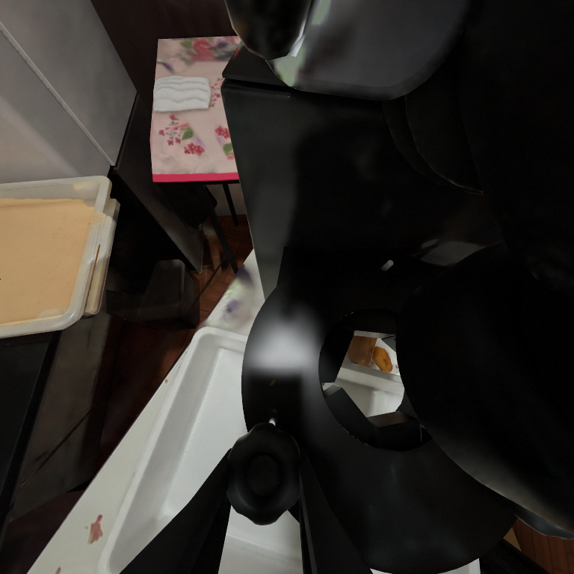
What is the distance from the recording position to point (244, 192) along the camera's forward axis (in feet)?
0.541

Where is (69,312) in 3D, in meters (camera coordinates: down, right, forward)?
(0.043, -0.370, 0.345)

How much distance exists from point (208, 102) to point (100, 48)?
39.2 centimetres

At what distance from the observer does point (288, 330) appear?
0.155 m

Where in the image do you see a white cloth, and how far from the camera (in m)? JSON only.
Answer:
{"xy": [169, 90], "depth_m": 0.567}

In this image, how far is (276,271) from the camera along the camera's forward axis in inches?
11.27

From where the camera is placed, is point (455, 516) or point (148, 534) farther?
point (148, 534)

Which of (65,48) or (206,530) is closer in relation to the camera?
(206,530)

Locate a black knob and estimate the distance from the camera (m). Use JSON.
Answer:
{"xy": [273, 452], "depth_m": 0.093}

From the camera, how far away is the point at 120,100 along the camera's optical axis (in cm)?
68.0

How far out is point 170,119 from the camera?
1.851ft

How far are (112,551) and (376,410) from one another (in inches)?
16.11

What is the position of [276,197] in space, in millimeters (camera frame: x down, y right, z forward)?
(-72, -9, 164)

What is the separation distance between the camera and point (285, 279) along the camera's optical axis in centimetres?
16.9

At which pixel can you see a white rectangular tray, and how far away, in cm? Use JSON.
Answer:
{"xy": [90, 289], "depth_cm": 39.5}

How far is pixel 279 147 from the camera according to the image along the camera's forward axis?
0.127 m

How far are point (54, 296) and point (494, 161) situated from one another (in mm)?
589

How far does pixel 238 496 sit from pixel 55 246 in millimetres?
607

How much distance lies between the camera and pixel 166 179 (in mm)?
509

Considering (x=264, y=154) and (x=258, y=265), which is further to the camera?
(x=258, y=265)
